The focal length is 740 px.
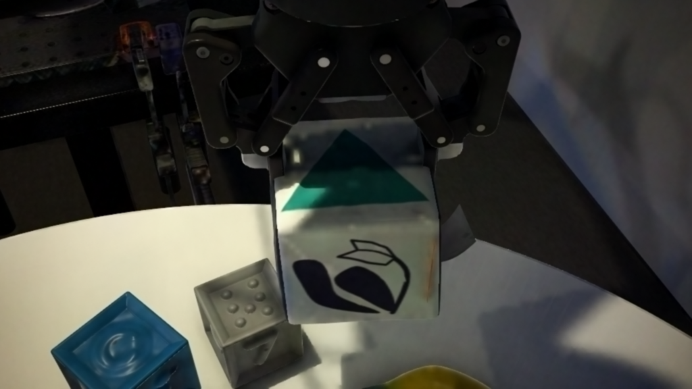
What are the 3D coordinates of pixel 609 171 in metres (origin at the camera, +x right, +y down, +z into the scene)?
(0.549, -0.047, 1.542)

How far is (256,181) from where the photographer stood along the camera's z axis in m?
1.685

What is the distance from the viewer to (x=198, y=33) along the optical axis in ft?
0.996

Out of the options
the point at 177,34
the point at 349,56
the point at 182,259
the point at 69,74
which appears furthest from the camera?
the point at 69,74

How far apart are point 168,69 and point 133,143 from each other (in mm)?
1163

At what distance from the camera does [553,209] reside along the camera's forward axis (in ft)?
5.309

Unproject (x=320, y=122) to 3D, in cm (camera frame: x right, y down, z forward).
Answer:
(-1.3, -3.8, 38.7)

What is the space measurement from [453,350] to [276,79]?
273 mm

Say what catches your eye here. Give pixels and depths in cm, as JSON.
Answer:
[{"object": "gray cube", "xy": [246, 347], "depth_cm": 48.6}, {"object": "white toy cube", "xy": [355, 242], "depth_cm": 34.4}]

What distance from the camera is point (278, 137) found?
338mm

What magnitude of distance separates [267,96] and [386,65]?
6.7 centimetres

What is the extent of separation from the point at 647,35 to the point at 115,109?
100.1cm

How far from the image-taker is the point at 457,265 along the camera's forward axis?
22.86 inches

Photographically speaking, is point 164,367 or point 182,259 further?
point 182,259

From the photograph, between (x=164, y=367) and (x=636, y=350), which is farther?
(x=636, y=350)

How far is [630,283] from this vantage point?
1480 mm

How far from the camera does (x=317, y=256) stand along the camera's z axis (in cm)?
34.8

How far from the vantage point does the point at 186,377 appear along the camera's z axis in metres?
0.434
